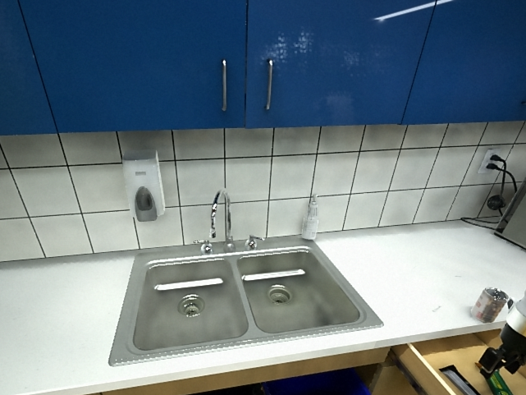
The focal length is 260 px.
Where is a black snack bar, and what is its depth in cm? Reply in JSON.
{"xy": [459, 383], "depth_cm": 80.6}
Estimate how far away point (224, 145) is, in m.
1.071
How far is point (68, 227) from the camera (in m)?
1.126
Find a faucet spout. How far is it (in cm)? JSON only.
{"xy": [227, 199], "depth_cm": 107.8}
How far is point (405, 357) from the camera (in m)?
0.861
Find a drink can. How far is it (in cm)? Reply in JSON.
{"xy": [487, 301], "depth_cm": 81.1}
